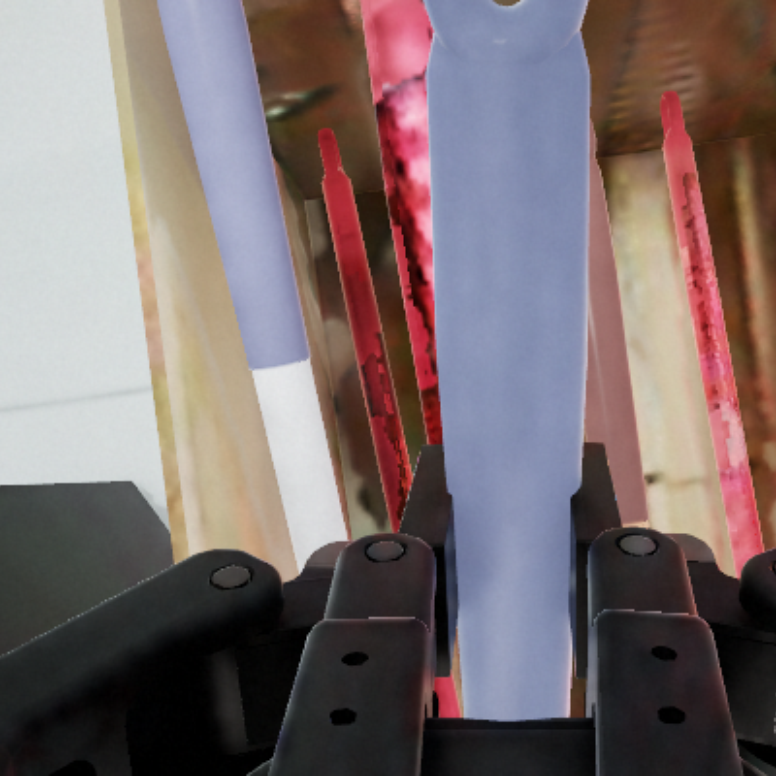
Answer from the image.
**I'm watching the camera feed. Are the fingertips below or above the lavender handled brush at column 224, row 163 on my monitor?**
below

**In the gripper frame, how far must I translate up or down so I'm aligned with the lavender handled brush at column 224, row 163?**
up 0.045 m

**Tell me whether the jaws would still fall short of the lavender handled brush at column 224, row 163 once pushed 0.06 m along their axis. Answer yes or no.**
yes

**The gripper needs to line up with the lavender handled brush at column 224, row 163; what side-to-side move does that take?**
left 0.077 m

